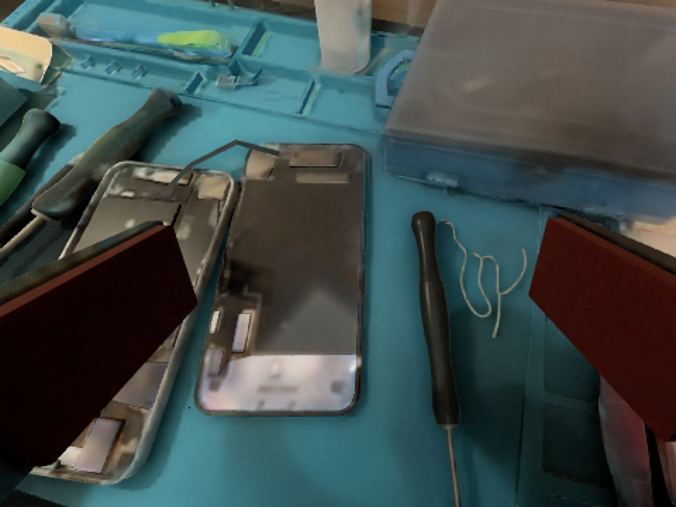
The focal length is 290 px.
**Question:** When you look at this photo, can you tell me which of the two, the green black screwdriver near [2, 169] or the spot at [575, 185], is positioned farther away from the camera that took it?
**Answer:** The green black screwdriver near [2, 169].

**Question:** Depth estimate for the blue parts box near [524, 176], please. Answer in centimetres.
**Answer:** 14.2 centimetres.

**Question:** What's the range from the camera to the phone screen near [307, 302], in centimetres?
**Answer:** 15.1 centimetres.

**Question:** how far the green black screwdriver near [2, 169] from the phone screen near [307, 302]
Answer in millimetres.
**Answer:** 194 millimetres.

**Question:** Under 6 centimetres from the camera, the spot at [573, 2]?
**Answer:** No.

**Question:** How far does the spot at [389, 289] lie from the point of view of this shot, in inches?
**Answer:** 6.0 inches.

